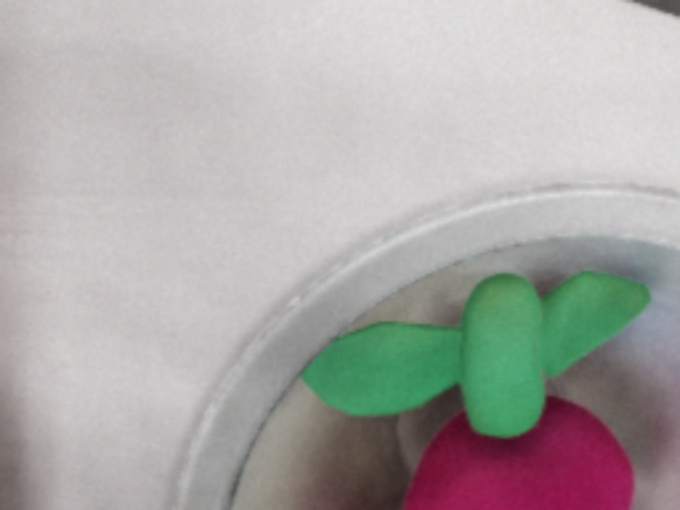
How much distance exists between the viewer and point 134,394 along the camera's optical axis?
0.554 ft

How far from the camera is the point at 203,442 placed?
17.1 cm

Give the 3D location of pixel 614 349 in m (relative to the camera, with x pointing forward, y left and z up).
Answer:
(0.238, -0.076, -0.026)

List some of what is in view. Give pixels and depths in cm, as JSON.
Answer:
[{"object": "pink plush toy", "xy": [524, 490], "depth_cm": 20.4}]

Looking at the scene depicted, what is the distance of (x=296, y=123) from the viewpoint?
15.9cm

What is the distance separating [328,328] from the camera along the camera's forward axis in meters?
0.168

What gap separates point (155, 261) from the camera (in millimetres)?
163

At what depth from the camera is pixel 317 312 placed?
0.167 metres

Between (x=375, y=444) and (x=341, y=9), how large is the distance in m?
0.130

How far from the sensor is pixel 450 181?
0.165m

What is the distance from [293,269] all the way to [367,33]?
0.141ft

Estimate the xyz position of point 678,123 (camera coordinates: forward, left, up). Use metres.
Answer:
(0.166, -0.064, 0.025)

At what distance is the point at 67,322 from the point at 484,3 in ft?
0.300

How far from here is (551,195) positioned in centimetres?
16.6
